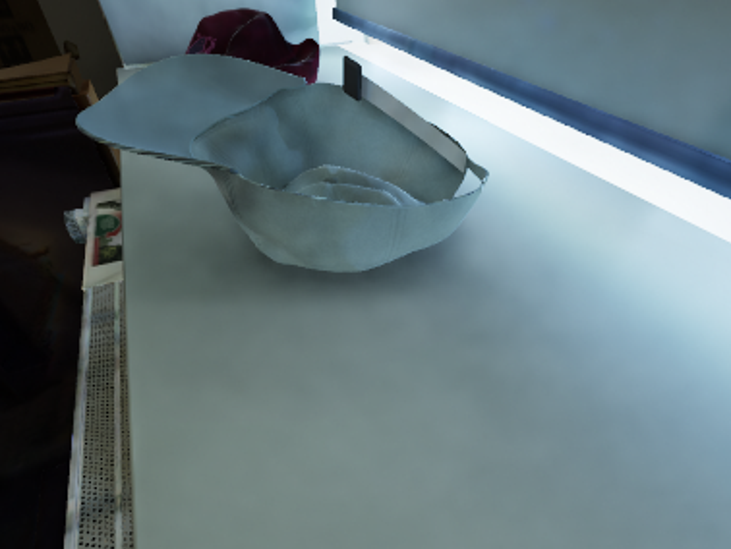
> What distance is the point at (x=279, y=202) from the camera at?
A) 5 inches B) 21 inches C) 10 inches D) 41 inches
C) 10 inches
> How far away from the viewer does the point at (x=333, y=184) sit?
A) 4 inches B) 7 inches C) 14 inches D) 2 inches
C) 14 inches
> Compare the point at (x=407, y=29) with the point at (x=581, y=55): which one is closer to the camera?
A) the point at (x=407, y=29) B) the point at (x=581, y=55)
B) the point at (x=581, y=55)
